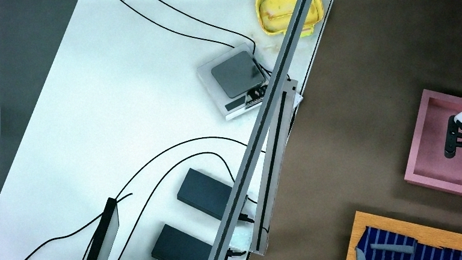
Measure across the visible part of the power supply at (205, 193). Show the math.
Actual size ≈ 9.9 cm
Edges: (198, 209), (212, 178)
Size in the image = sqrt((212 - 198)^2 + (209 - 178)^2) = 34 px
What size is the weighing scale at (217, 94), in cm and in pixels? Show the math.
Actual size ≈ 19.3 cm
Edges: (219, 56), (252, 108)
Size in the image = sqrt((252 - 219)^2 + (108 - 56)^2) = 62 px
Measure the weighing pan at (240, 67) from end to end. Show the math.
Actual size ≈ 12.4 cm
Edges: (220, 85), (255, 65)
Size in the image = sqrt((255 - 220)^2 + (85 - 65)^2) = 40 px
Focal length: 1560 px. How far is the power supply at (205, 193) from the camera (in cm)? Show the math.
Depth = focal length * actual size / size in the image = 1560 * 9.9 / 34 = 454.2 cm
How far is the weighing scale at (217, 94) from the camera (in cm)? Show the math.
Depth = focal length * actual size / size in the image = 1560 * 19.3 / 62 = 485.6 cm
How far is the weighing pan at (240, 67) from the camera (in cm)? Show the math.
Depth = focal length * actual size / size in the image = 1560 * 12.4 / 40 = 483.6 cm
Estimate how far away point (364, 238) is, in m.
4.396
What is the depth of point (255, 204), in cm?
451.7
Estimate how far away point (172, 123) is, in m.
4.600
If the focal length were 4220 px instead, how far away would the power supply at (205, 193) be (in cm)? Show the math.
Depth = focal length * actual size / size in the image = 4220 * 9.9 / 34 = 1228.8 cm
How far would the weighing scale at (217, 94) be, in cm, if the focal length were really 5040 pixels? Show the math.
Depth = focal length * actual size / size in the image = 5040 * 19.3 / 62 = 1568.9 cm
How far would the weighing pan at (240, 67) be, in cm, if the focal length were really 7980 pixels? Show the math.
Depth = focal length * actual size / size in the image = 7980 * 12.4 / 40 = 2473.8 cm
